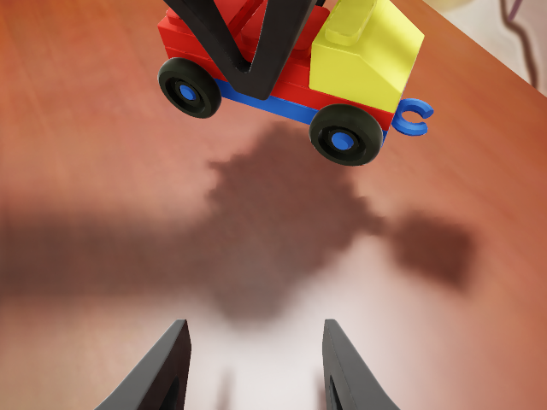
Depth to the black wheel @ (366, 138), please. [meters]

0.127

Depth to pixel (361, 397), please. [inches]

2.9

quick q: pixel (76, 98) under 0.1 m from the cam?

No.

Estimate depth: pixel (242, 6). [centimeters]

13.4

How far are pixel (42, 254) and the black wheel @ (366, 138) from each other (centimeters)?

20.5

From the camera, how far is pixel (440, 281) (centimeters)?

20.2

